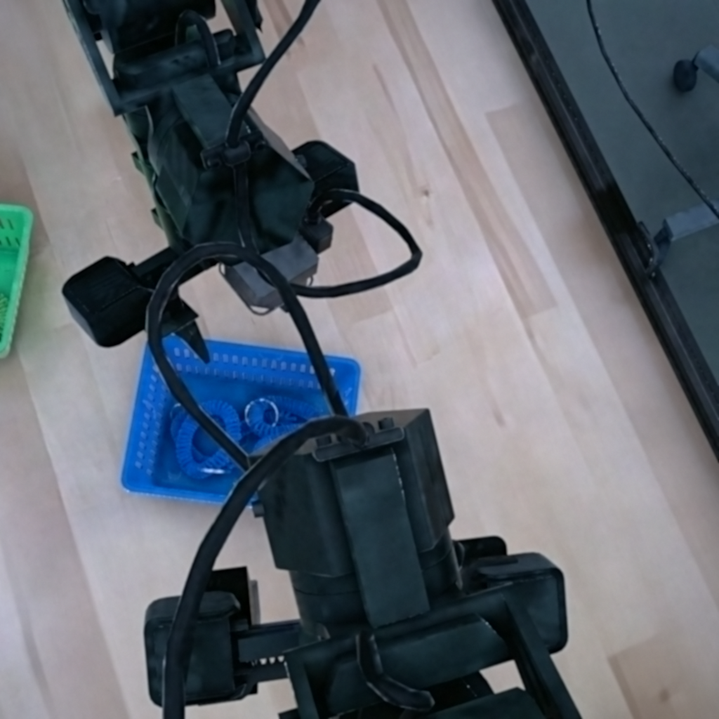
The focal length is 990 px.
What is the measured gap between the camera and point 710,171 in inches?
71.76

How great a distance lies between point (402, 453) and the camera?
1.024 feet

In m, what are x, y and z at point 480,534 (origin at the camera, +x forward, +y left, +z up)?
(0.743, -0.091, -0.131)

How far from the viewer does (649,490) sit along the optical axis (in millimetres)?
764

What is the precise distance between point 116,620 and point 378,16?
0.548 m

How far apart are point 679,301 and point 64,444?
1.282 m

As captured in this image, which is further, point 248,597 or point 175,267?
point 248,597

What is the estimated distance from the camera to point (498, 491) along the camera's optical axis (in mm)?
754

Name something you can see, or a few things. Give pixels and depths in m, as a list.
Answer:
- blue ring (209, 468): 0.719 m

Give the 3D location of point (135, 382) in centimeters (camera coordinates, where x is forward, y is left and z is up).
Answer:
(75.6, 17.1, -1.7)

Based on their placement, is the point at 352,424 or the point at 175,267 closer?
the point at 352,424

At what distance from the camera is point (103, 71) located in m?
0.444

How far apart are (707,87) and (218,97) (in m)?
1.655

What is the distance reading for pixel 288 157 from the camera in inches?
17.61

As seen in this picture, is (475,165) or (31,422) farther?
(475,165)

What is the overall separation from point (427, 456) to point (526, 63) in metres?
0.618

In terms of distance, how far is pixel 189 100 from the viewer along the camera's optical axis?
443 millimetres

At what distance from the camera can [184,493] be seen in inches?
26.55
